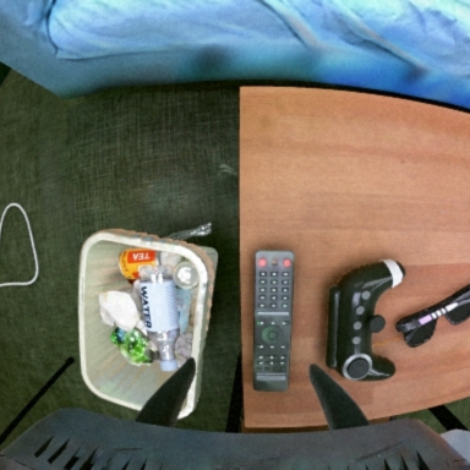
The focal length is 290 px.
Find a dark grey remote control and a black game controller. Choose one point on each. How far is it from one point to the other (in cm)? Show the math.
Dark grey remote control: pixel (278, 349), depth ≈ 31.5 cm
Black game controller: pixel (344, 322), depth ≈ 30.2 cm
Gap in the image plane ≈ 8.2 cm
Depth gap = 31.5 − 30.2 = 1.3 cm
Total distance = √(gap in the image plane² + depth gap²) = √(8.2² + 1.3²) = 8.3 cm
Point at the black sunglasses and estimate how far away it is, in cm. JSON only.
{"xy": [424, 327], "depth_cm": 32.7}
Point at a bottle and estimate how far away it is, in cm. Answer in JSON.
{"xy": [162, 309], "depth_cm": 46.0}
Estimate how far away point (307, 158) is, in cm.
32.2
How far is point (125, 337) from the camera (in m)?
0.52
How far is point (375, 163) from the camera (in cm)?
32.2
